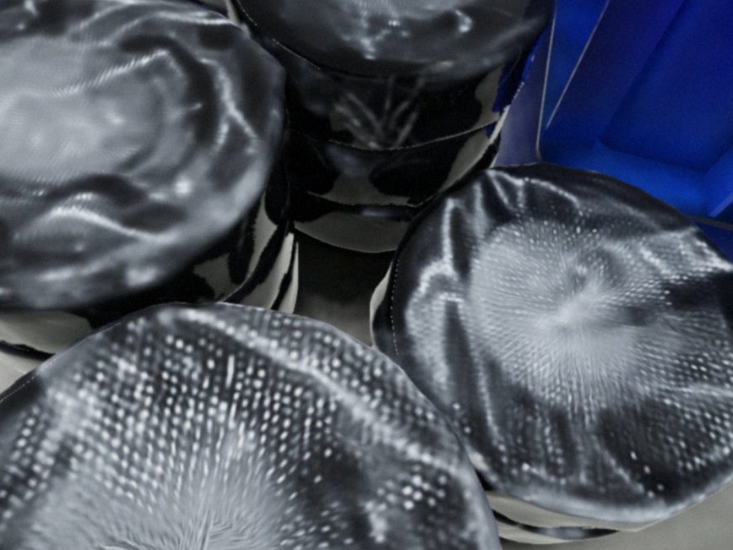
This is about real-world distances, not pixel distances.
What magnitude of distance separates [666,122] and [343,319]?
0.102 metres

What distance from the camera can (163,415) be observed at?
0.237 feet

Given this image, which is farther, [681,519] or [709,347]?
[681,519]

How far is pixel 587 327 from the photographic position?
0.356 feet

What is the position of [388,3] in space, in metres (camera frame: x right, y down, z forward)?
(0.005, -0.058, 0.118)

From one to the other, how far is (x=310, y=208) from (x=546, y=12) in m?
0.071

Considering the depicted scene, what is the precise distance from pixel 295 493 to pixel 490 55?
0.088 meters

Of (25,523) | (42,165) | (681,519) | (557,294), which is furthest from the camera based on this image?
(681,519)

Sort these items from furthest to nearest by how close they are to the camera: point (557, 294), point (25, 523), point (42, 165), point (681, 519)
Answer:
point (681, 519) → point (557, 294) → point (42, 165) → point (25, 523)

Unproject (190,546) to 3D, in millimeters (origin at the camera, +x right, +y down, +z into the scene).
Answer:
(-21, 33, 66)

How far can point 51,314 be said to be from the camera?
3.17 inches

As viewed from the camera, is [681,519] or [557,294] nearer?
[557,294]

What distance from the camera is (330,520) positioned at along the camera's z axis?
6.8 cm

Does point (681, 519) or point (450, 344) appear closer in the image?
point (450, 344)

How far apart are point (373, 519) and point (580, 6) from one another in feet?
0.640

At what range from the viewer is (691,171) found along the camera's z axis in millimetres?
165

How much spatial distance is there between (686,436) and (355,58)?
9.2 cm

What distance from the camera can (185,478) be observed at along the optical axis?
6.9 cm

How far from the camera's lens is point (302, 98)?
0.114 m

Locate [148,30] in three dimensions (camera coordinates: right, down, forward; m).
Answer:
(-0.043, -0.048, 0.108)

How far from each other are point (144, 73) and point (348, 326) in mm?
80

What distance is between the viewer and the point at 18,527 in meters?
0.064

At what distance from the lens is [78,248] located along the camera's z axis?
82 mm
